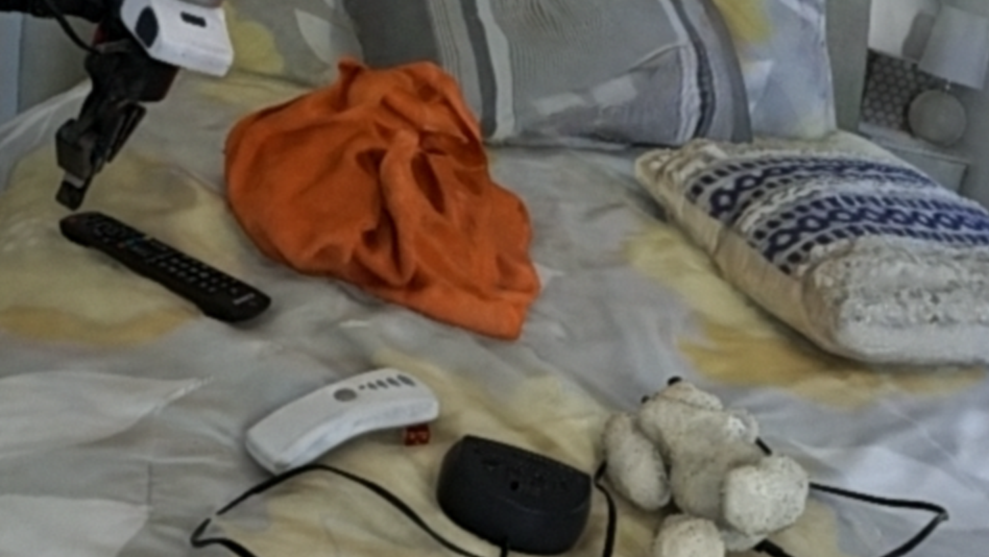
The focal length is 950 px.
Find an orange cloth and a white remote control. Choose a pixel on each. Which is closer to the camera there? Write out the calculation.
Orange cloth: at (411, 233), depth ≈ 75.9 cm
White remote control: at (350, 398), depth ≈ 62.1 cm
Depths: 62.1 < 75.9
Closer to the camera: white remote control
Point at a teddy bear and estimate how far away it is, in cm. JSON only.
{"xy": [682, 415], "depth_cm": 60.8}
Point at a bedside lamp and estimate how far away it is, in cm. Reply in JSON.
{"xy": [966, 50], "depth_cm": 184.5}
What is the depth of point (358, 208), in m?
0.80
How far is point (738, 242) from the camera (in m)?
1.00
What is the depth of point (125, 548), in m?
0.49
